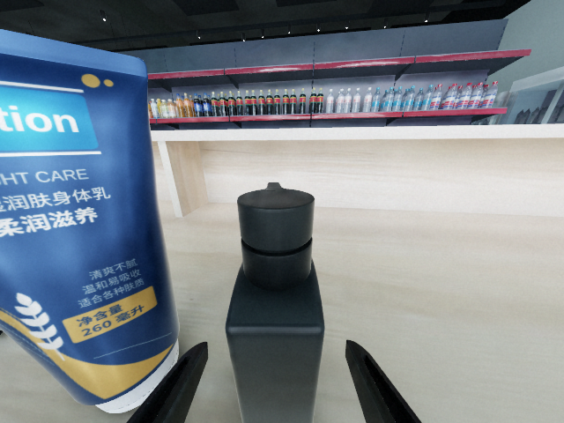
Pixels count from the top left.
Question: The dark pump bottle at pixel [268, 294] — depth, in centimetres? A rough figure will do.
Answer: 7cm

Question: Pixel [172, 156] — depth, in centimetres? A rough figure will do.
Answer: 36cm

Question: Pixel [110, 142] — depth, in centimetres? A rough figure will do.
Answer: 8cm

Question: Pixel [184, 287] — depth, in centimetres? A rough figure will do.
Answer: 20cm

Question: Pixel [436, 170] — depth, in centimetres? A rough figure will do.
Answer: 39cm

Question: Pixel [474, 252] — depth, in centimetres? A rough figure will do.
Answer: 27cm

